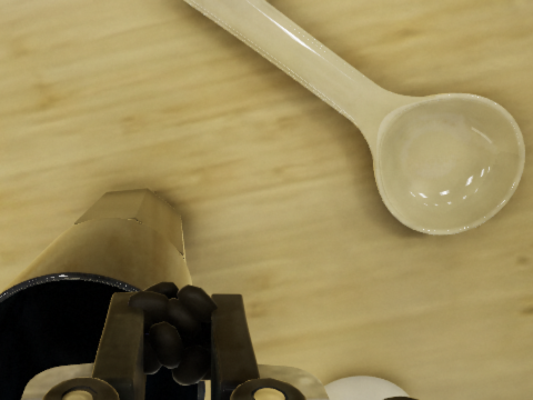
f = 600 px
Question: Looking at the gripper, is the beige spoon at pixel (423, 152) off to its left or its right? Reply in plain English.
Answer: Easy: right.

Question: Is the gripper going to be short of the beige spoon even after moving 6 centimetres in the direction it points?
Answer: Yep.

